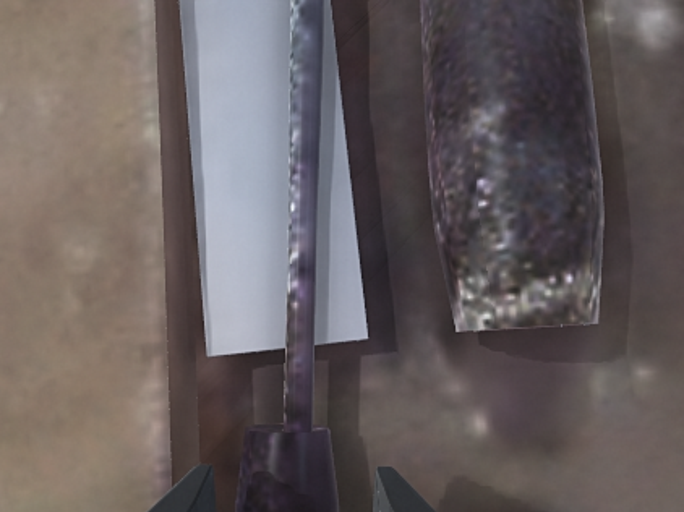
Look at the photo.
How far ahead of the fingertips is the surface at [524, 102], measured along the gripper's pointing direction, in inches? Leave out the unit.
1.0

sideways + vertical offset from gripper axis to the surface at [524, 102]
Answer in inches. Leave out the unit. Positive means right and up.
1.6, 2.6

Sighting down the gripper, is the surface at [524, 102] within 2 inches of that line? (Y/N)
N

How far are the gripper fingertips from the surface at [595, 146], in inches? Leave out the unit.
3.3

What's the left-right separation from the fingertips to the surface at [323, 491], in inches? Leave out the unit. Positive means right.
0.2

